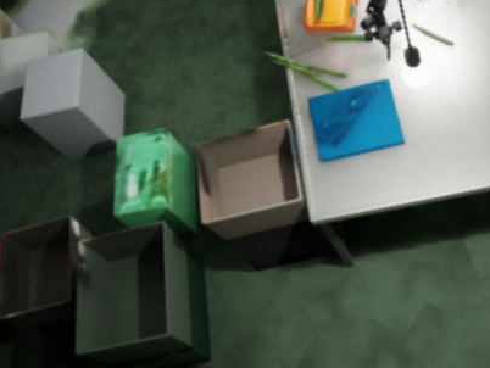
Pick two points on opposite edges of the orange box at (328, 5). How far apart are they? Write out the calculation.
True size ≈ 28.1 cm
Opposite edges: (304, 6), (358, 5)
Size in the image = sqrt((358 - 304)^2 + (6 - 5)^2) = 54 px
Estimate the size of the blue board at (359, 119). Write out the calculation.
True size ≈ 40.3 cm
Opposite edges: (314, 131), (397, 111)
Size in the image = sqrt((397 - 314)^2 + (131 - 111)^2) = 85 px
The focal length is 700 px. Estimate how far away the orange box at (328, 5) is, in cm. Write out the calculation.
Distance from the camera = focal length * true size / size in the image = 700 * 28.1 / 54 = 364.3 cm
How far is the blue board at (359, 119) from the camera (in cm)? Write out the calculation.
Distance from the camera = focal length * true size / size in the image = 700 * 40.3 / 85 = 331.9 cm
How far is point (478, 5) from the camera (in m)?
3.503
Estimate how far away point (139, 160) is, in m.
4.026
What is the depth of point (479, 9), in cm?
349.1
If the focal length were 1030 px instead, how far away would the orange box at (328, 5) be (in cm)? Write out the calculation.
Distance from the camera = focal length * true size / size in the image = 1030 * 28.1 / 54 = 536.0 cm
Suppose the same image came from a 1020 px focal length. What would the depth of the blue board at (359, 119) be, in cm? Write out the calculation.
Distance from the camera = focal length * true size / size in the image = 1020 * 40.3 / 85 = 483.6 cm
